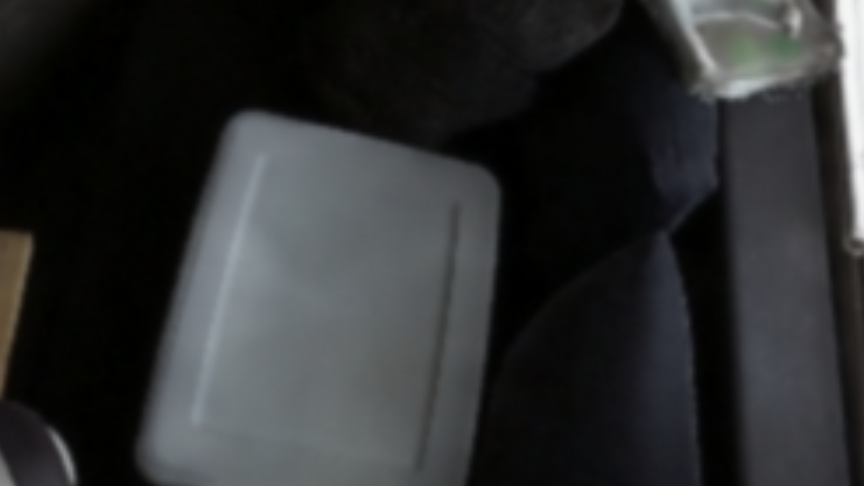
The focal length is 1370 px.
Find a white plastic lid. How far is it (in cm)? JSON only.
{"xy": [341, 358], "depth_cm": 180.1}
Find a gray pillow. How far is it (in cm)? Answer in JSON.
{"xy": [407, 22], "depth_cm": 198.8}
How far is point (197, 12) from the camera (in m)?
2.26
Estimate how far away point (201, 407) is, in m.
1.72
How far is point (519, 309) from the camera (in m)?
2.04
